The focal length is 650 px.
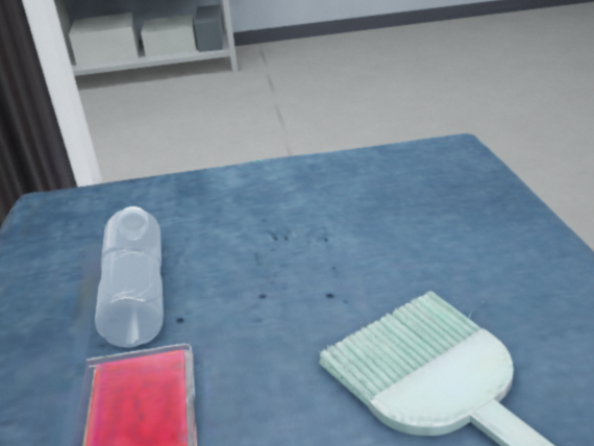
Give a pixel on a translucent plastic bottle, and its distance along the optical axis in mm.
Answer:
(122, 275), 549 mm

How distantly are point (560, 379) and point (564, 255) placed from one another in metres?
0.17

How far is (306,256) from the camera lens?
64.7cm

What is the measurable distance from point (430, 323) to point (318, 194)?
26.2cm

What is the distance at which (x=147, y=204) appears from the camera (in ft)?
2.51

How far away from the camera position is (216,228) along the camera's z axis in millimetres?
706

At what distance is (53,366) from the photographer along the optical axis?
543mm

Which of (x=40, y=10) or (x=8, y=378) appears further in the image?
(x=40, y=10)

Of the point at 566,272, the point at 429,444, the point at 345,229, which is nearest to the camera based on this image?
the point at 429,444

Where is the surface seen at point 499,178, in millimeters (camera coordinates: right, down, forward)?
(235, -51, 749)

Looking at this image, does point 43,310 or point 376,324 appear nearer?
point 376,324

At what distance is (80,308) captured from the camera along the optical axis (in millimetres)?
606

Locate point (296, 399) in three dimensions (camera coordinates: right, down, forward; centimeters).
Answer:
(0.0, 13.3, 49.0)

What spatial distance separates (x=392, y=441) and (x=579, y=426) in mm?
130

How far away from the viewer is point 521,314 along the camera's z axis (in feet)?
1.81

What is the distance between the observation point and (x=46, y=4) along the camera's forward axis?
109.3 cm

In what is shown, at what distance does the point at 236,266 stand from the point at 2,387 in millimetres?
231

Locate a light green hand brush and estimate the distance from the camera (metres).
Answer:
[399,361], 0.500 metres

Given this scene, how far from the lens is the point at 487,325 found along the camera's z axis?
542 mm
